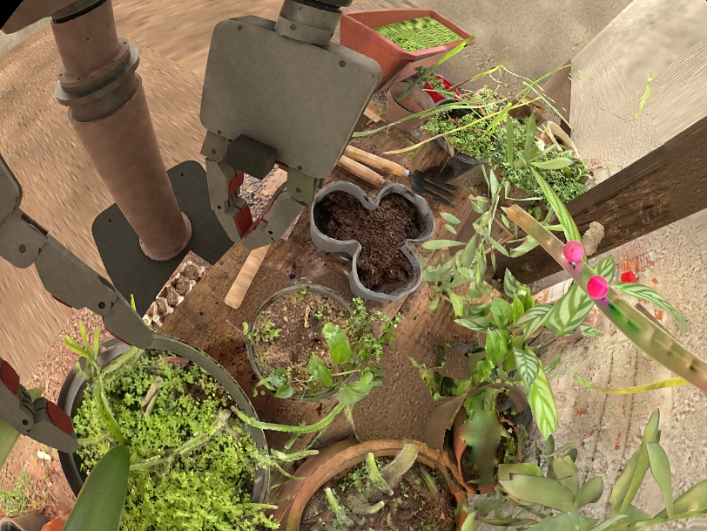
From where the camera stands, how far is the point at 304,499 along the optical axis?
28.4 cm

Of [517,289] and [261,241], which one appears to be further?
[517,289]

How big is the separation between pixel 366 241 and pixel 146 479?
43.4 centimetres

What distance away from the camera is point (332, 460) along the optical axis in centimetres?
31.3

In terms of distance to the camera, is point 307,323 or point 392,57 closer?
point 307,323

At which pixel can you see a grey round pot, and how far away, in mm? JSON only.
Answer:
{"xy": [315, 365], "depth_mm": 275}

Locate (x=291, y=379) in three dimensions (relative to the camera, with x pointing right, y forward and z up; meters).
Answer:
(-0.070, 0.320, -0.125)

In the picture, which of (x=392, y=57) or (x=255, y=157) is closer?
(x=255, y=157)

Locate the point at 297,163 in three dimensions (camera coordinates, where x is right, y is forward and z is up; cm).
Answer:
(-5.1, 26.7, 9.3)

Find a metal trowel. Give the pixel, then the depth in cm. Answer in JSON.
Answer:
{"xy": [242, 276], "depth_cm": 41.9}

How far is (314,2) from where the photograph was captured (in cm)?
16.1

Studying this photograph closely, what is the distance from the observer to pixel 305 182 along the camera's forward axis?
28.3 cm

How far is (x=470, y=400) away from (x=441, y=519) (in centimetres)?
19.1

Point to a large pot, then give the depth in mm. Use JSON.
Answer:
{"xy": [157, 401], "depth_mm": 270}

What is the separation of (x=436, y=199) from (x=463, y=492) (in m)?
0.53

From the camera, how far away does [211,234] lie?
95.5 centimetres

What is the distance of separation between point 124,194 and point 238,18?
557mm

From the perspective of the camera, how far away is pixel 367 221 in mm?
484

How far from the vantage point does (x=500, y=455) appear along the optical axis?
1.208 feet

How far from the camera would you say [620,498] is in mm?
126
